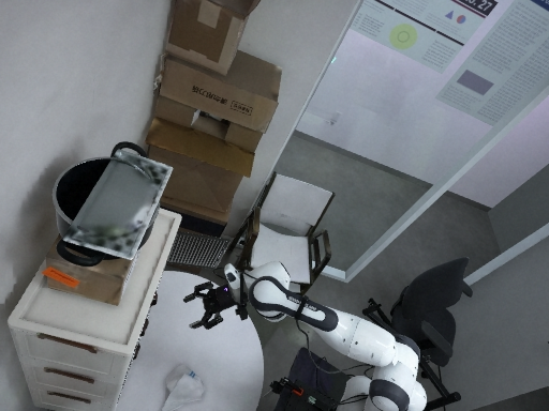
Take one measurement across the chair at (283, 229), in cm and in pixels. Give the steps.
Actual span ≈ 62.6 cm
Opposite edges: (248, 215), (331, 249)
Span in the image = √((331 − 248)² + (249 − 215)²) = 90 px
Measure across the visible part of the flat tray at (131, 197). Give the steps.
Actual span ≈ 14.6 cm
Opposite edges: (91, 192), (151, 218)
Span in the image = √((151 − 91)² + (218 − 192)²) = 65 px
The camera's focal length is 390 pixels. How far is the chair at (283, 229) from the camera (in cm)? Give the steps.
Distance from the camera = focal length × actual span / span in the image = 390 × 62.6 / 90 = 271.3 cm
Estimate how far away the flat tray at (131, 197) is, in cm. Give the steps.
Distance from the camera = focal length × actual span / span in the image = 390 × 14.6 / 65 = 87.6 cm
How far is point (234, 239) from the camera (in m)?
3.011
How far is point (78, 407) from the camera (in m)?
1.435
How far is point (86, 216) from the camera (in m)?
0.852
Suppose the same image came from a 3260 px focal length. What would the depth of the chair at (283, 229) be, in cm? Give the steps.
Distance from the camera = focal length × actual span / span in the image = 3260 × 62.6 / 90 = 2267.5 cm
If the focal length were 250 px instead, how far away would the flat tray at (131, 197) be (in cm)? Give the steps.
Distance from the camera = focal length × actual span / span in the image = 250 × 14.6 / 65 = 56.2 cm
